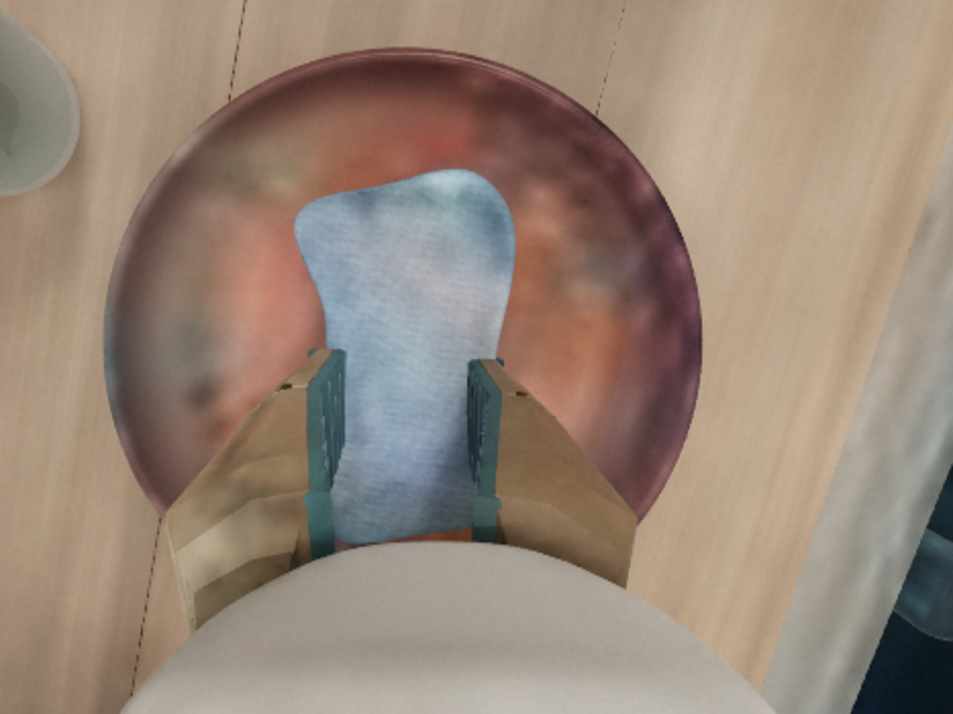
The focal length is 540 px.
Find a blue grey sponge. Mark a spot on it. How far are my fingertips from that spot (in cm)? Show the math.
Where the fingertips would meet: pixel (409, 384), depth ≈ 19.5 cm
Blue grey sponge: pixel (390, 317), depth ≈ 17.7 cm
Forward = object depth - fingertip depth = 17.7 - 19.5 = -1.8 cm
Right of the fingertips ≈ -0.6 cm
Down from the fingertips ≈ -2.4 cm
Straight-line distance = sqrt(forward^2 + right^2 + down^2) = sqrt((-1.8)^2 + (-0.6)^2 + (-2.4)^2) = 3.1 cm
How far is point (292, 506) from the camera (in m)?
0.103
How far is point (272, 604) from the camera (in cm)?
7.7
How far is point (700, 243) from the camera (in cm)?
22.9
